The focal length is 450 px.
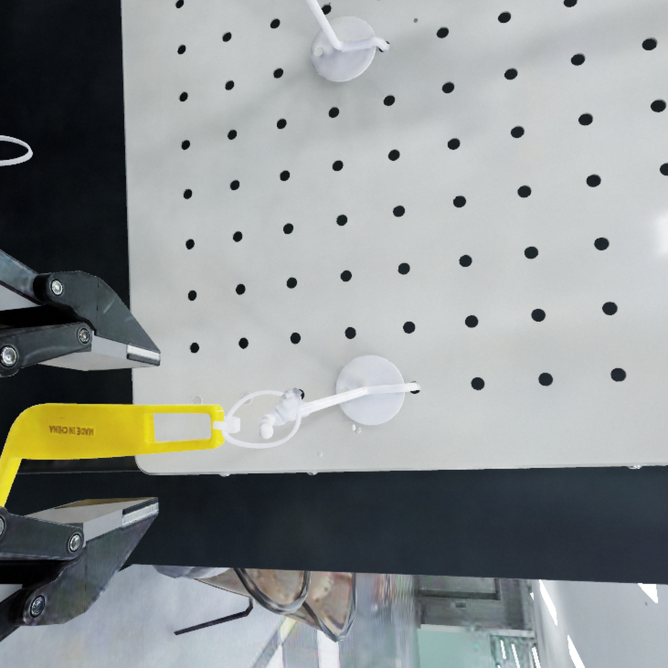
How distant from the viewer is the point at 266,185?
0.789ft

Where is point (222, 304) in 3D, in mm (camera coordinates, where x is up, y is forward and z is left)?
(16, 241, 60)

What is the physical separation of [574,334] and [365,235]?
0.107 meters

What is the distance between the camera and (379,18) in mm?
233

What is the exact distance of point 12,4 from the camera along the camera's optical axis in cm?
38.0

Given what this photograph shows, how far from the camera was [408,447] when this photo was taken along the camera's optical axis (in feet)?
0.697

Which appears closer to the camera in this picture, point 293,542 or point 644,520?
point 644,520

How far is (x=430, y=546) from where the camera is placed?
241 millimetres

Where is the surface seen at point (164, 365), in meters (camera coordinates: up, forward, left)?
(-0.018, 0.247, 0.094)

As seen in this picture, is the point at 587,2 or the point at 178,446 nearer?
the point at 178,446

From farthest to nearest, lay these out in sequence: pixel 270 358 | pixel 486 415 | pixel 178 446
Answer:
pixel 270 358 > pixel 486 415 > pixel 178 446

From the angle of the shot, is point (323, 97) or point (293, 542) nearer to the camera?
point (323, 97)

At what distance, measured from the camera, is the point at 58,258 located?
0.340m

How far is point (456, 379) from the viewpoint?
0.210m

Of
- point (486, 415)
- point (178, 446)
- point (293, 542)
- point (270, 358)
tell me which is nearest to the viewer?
point (178, 446)

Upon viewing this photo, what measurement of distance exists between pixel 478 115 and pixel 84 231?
11.25 inches

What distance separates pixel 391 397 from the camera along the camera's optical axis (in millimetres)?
214

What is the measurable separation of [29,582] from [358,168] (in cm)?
20.8

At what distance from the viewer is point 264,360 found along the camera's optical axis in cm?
23.3

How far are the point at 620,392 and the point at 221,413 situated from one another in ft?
0.547

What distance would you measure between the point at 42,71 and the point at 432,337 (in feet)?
1.276

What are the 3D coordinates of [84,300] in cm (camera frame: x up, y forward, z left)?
(0.9, 12.1, 6.8)

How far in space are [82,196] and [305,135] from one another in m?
0.206
